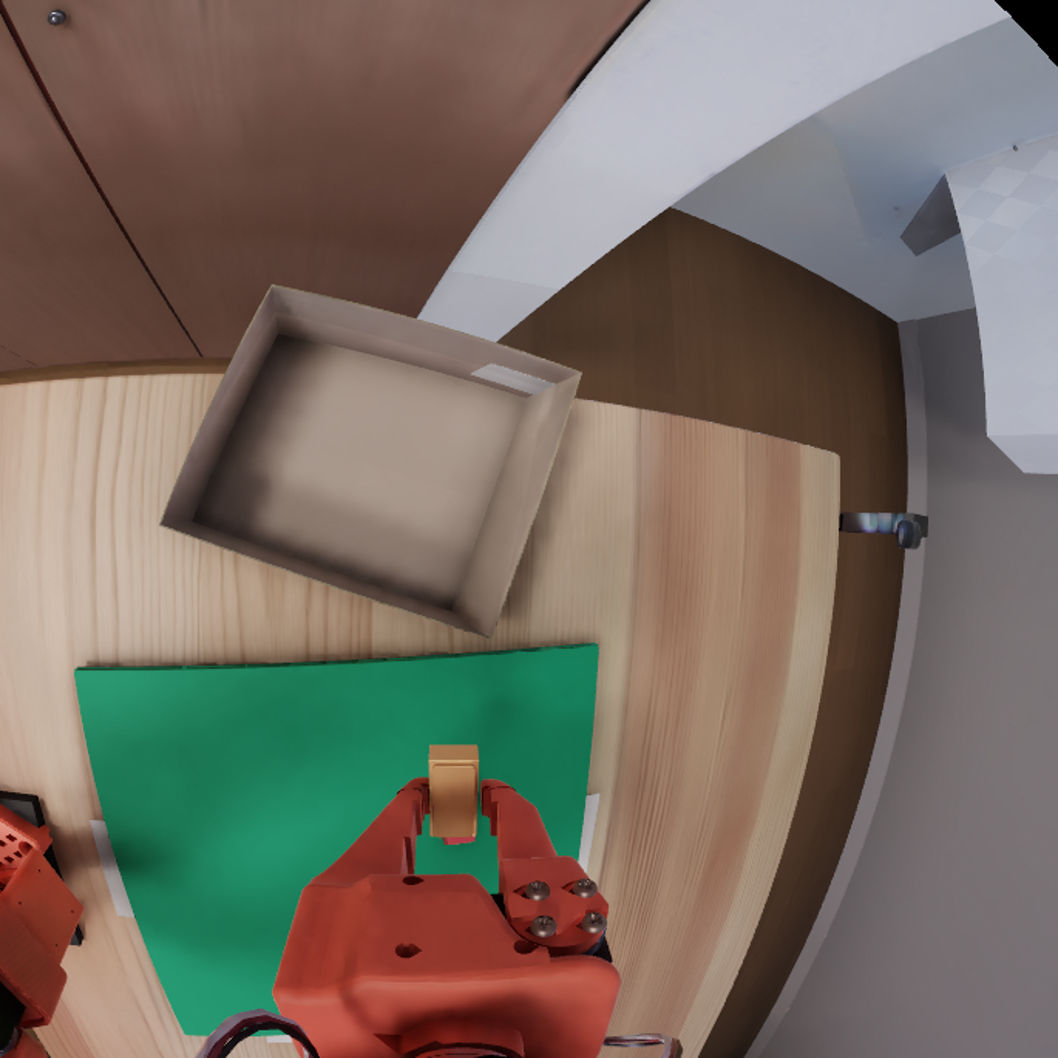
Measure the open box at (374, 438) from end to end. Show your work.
True size ≈ 10.7 cm
Edges: (325, 585), (416, 318)
Size in the image = √((416 - 325)² + (585 - 318)²) = 282 px
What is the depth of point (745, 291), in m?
1.145
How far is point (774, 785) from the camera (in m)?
0.337
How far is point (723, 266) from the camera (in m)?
1.121
